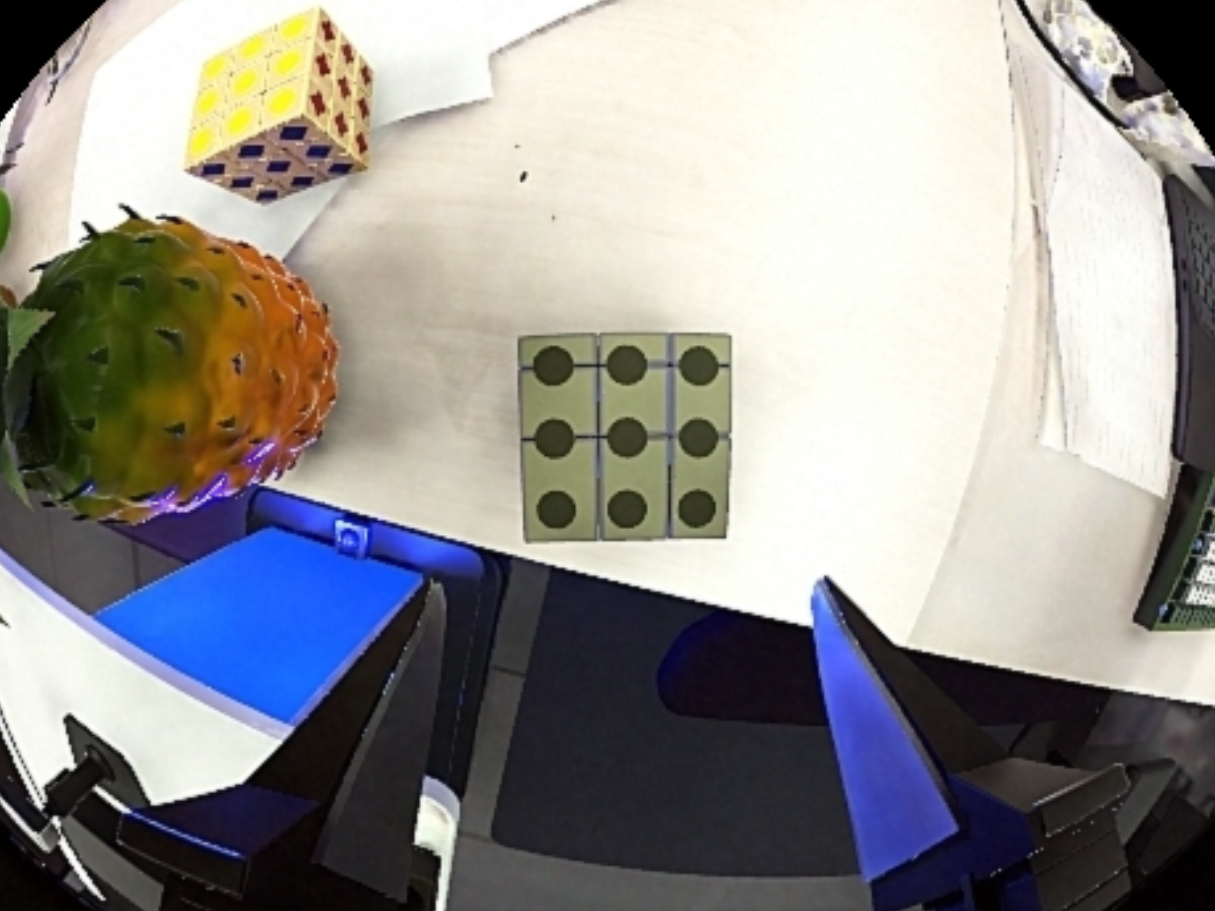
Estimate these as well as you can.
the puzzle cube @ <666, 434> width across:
2.2 in
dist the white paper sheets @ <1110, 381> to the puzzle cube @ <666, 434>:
11.4 in
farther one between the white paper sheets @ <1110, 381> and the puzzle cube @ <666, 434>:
the white paper sheets
